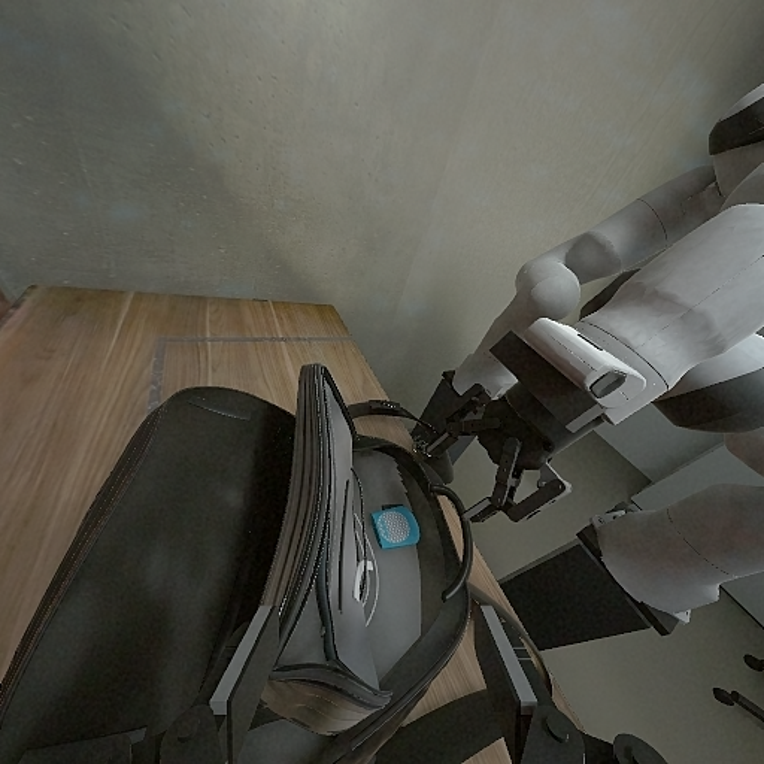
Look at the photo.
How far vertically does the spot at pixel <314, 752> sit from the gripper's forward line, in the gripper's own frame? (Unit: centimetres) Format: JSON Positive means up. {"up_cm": -23.1}
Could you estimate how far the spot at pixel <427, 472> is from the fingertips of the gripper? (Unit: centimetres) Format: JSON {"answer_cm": 38.4}
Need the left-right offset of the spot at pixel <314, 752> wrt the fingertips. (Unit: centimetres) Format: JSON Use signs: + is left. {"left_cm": 5.9}
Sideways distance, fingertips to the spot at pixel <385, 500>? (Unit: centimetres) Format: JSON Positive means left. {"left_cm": -0.8}
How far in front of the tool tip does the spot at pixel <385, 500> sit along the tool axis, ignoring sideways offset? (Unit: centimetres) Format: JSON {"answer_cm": 29.1}
